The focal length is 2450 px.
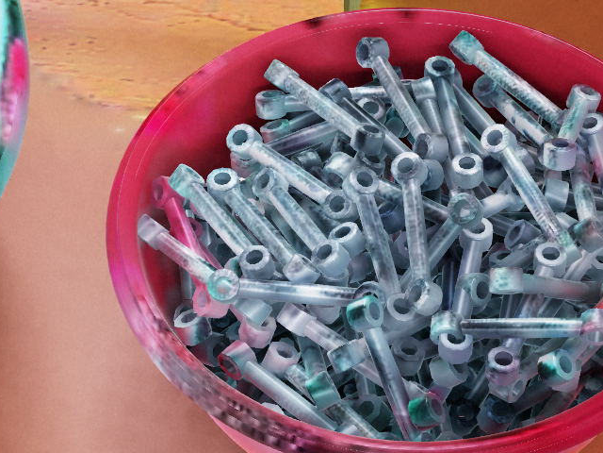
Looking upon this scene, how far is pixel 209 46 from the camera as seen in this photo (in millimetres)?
930

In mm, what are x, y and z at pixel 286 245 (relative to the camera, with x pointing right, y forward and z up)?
(-5, 761, -6)

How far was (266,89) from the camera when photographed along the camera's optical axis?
32.87 inches

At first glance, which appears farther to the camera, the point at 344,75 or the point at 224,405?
the point at 344,75

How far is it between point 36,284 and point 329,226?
0.13 metres

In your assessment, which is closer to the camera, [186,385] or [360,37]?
[186,385]

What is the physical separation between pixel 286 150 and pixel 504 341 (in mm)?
113

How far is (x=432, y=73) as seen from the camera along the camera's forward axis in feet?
2.68

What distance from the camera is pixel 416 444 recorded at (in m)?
0.72

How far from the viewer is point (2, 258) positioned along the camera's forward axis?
85.9cm

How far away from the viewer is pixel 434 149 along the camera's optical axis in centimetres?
79.3

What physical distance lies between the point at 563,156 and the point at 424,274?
0.207 feet

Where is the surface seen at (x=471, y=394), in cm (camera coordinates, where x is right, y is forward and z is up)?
(5.3, 76.4, -5.2)

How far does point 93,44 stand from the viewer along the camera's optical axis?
3.051 feet

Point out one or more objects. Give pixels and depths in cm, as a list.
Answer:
- metal fitting (467, 239): 76.7 cm

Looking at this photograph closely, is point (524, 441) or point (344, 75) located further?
point (344, 75)

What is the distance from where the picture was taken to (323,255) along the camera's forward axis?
757mm

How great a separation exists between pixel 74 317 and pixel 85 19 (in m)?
0.15
